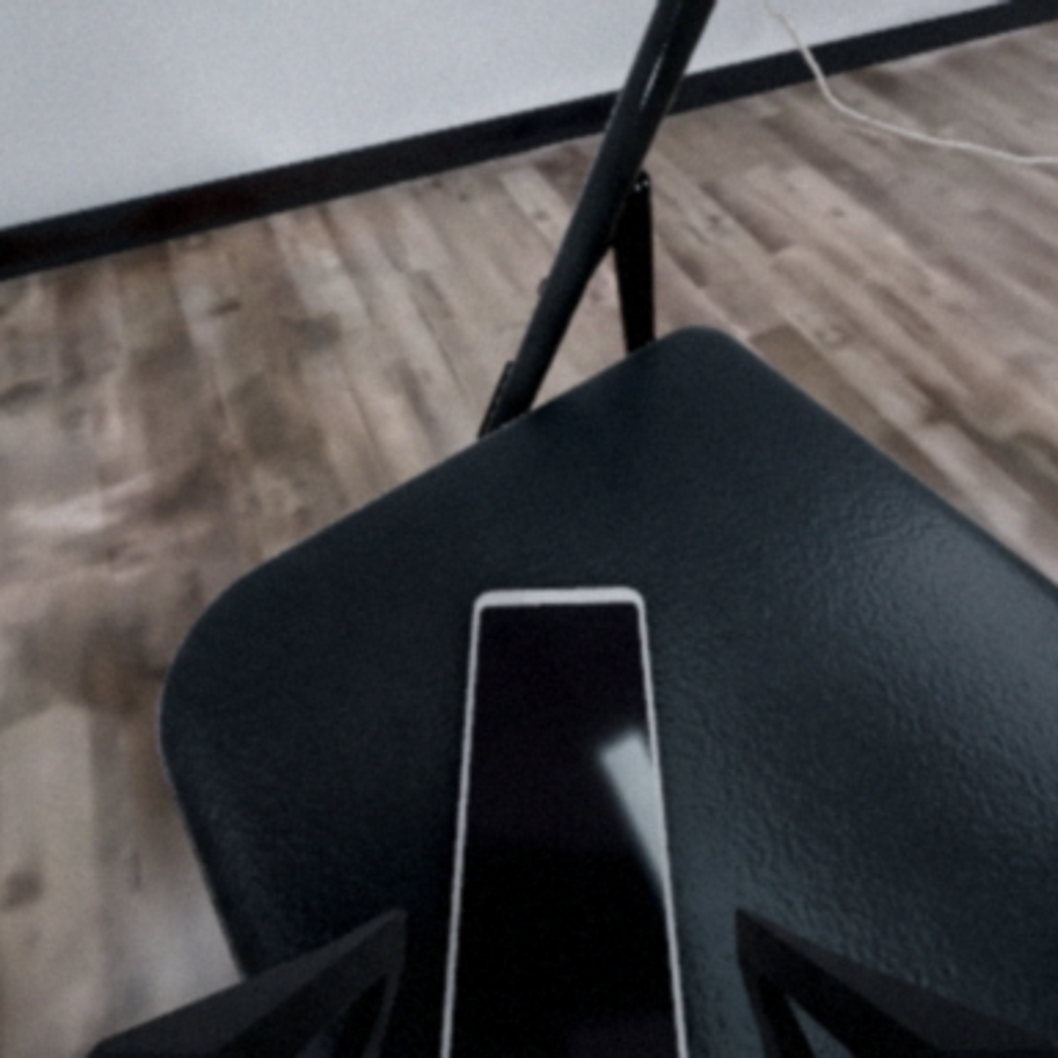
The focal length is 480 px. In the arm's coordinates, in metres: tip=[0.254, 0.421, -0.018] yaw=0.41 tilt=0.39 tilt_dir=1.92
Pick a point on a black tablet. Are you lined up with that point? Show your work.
Black tablet: at (582, 797)
Going straight down, the gripper lands at: (566, 894)
Offset right in the picture ≈ 0.006 m
Offset up in the picture ≈ 0.030 m
Picture right, in the arm's axes = (cos(yaw), sin(yaw)) = (cos(0.41), sin(0.41)) = (0.917, 0.399)
Picture up, in the arm's axes = (-sin(yaw), cos(yaw)) = (-0.399, 0.917)
Move = offset right * picture right + offset up * picture up = 0.006 * (0.917, 0.399) + 0.030 * (-0.399, 0.917) = (-0.006, 0.030) m
New position = tip + move = (0.254, 0.421) + (-0.006, 0.030) = (0.248, 0.451) m
Distance to move = sqrt((-0.006)^2 + 0.030^2) = 0.031 m
Lined up (within 0.02 m)? 0.031 >= 0.02, so no
